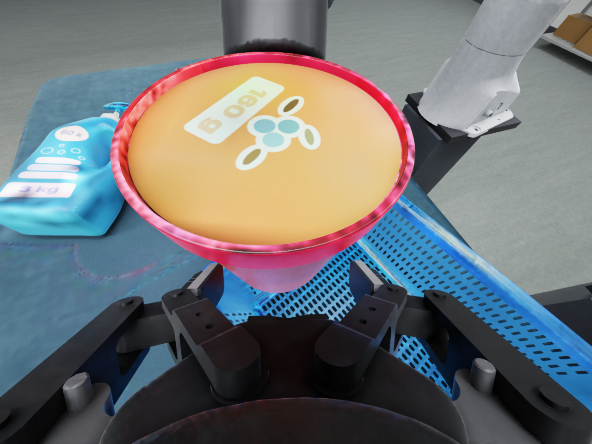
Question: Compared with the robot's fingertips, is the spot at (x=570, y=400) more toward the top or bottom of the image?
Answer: bottom

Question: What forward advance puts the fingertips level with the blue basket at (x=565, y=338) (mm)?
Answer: 22 mm

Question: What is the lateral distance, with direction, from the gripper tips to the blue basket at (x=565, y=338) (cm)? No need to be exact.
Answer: 26 cm to the right

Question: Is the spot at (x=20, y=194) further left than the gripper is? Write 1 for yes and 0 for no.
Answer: 1

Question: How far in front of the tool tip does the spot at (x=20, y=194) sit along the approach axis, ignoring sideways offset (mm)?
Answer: 156 mm

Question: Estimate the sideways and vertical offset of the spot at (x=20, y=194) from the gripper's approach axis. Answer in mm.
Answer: 347 mm to the left, 45 mm up

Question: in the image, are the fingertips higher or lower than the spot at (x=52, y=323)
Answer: higher

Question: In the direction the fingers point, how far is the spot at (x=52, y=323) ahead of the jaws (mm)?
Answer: 119 mm

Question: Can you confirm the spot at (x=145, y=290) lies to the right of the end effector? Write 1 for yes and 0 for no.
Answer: 0

